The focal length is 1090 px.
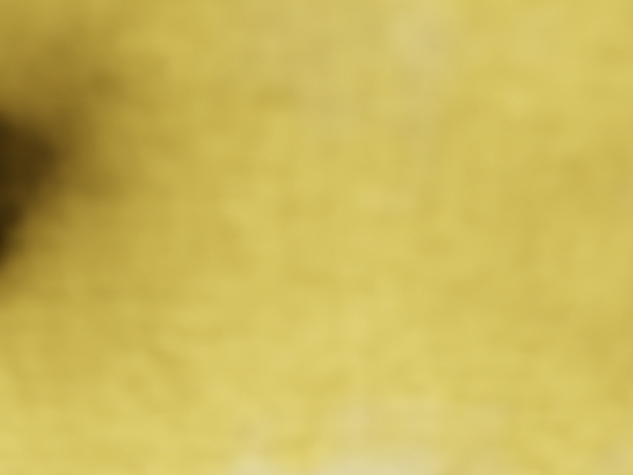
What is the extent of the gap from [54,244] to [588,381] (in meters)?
0.044

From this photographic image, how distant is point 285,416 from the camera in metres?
0.092

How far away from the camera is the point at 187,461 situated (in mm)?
95

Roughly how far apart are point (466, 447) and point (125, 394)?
2.9cm

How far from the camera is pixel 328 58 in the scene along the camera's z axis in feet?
0.251

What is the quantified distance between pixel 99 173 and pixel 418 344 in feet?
0.093

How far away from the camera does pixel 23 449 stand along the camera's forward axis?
0.309ft

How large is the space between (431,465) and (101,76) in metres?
0.043

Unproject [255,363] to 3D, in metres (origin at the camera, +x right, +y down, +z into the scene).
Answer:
(-0.005, 0.010, 0.089)

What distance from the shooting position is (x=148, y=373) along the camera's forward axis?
90mm

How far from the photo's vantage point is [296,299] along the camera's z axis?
86mm

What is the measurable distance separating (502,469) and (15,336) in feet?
0.140

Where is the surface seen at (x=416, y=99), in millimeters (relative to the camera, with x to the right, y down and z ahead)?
(7, -10, 77)

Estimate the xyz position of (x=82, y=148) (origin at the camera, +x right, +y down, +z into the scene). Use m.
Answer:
(-0.017, -0.006, 0.080)

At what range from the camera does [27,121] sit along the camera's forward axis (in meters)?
0.080

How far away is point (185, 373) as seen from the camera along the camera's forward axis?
0.090 meters

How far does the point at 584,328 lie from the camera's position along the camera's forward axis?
0.282 feet
